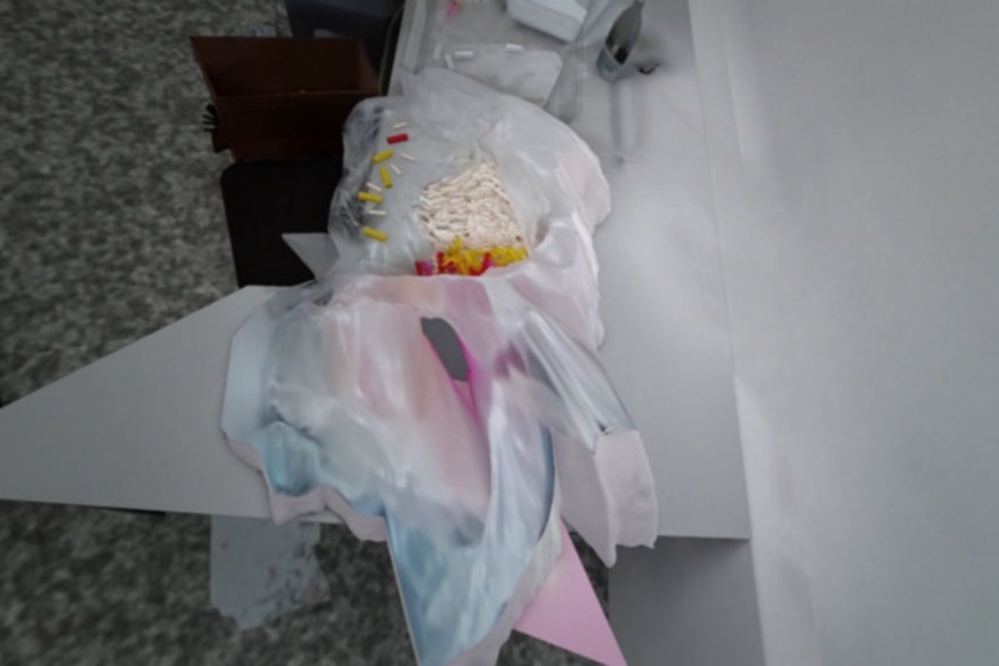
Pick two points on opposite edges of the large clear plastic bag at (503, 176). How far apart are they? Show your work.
Actual size ≈ 55.9 cm
Edge pixels: (343, 169), (607, 181)
Apparent size = √((607 - 343)² + (181 - 169)²) = 264 px
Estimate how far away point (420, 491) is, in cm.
76.2
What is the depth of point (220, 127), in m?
1.140
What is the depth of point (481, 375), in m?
0.780
